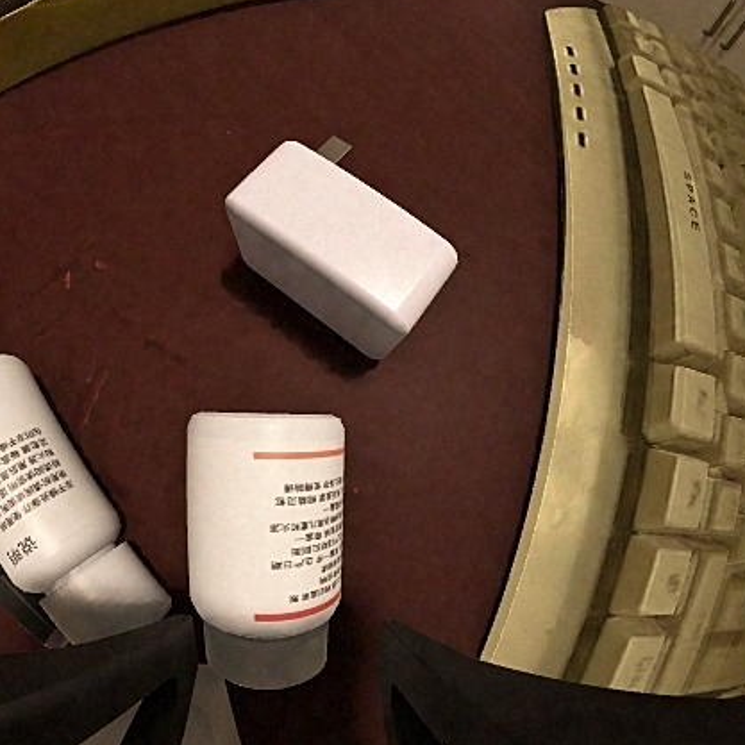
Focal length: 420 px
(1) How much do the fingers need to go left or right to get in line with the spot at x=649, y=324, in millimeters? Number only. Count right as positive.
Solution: 105
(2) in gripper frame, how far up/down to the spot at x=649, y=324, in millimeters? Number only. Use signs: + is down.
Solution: -69
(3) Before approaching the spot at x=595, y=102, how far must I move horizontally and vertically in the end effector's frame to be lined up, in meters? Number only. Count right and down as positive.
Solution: (0.118, -0.161)
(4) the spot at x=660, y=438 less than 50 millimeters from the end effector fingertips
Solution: No
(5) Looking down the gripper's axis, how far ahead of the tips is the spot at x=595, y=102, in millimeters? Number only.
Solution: 42
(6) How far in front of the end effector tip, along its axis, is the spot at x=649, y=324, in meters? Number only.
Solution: 0.021
